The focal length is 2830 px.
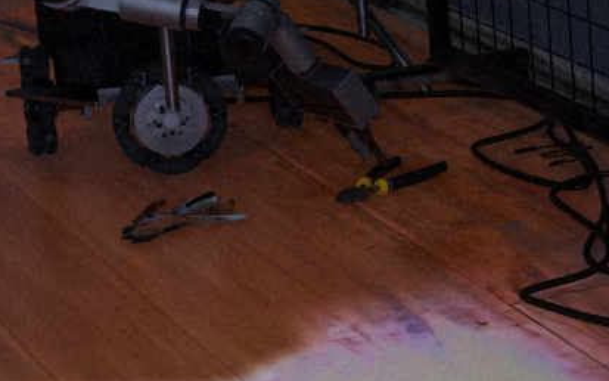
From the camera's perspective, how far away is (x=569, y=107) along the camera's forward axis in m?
4.127

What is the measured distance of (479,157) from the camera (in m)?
4.231

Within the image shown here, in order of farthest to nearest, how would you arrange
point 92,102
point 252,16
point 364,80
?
point 364,80
point 92,102
point 252,16

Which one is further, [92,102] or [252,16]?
[92,102]

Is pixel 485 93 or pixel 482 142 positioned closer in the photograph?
pixel 482 142

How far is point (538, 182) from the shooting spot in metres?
4.103

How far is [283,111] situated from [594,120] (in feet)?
1.901

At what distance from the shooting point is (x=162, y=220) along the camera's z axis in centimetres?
399.3

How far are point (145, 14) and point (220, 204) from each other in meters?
0.318

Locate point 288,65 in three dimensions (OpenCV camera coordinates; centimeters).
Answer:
(-2.3, -17.6, 399.5)

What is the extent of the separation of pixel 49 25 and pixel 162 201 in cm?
49.4

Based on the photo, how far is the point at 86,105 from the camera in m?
4.208

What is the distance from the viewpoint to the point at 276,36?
3.954 m

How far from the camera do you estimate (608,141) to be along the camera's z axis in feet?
13.174

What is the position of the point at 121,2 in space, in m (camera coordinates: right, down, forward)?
(-0.255, -0.262, 3.943)

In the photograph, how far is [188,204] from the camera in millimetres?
4061

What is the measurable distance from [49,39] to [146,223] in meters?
0.617
